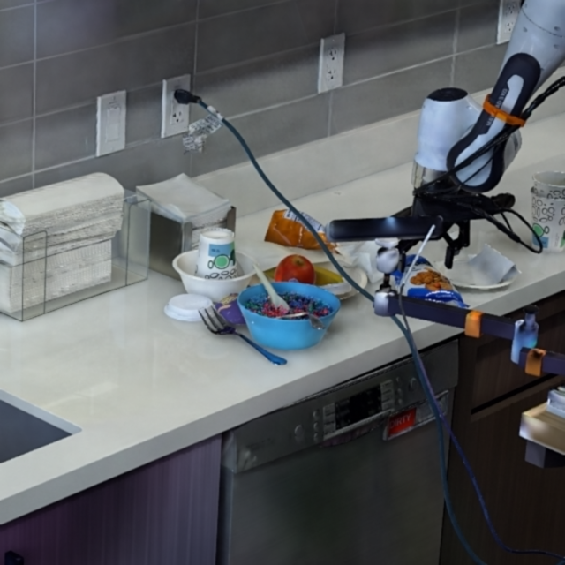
The distance between the lens and the paper cup at [546, 183] is 4.3 m.
Of pixel [271, 127] and pixel [250, 397], nearest the camera position is pixel [250, 397].
Relative to the camera, pixel [237, 563] sits at a depth of 3.7 m.
The range from the camera to the napkin at [187, 204] is 4.1 m.
Pixel [386, 193] sits 4.6 m from the camera.
